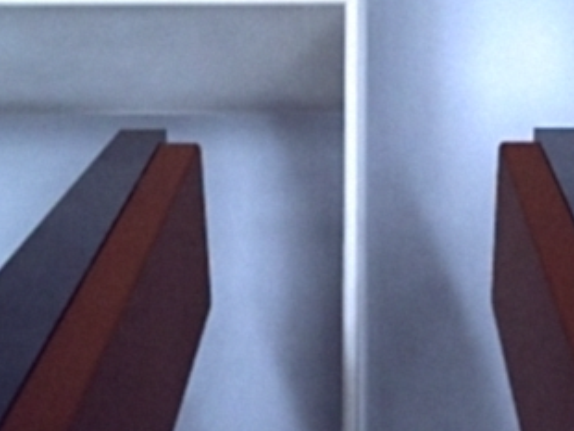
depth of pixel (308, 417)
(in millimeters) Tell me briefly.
Somewhere near 105 mm.
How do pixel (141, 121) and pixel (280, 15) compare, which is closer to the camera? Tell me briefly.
Pixel (280, 15), it seems.
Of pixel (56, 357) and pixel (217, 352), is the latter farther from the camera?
yes
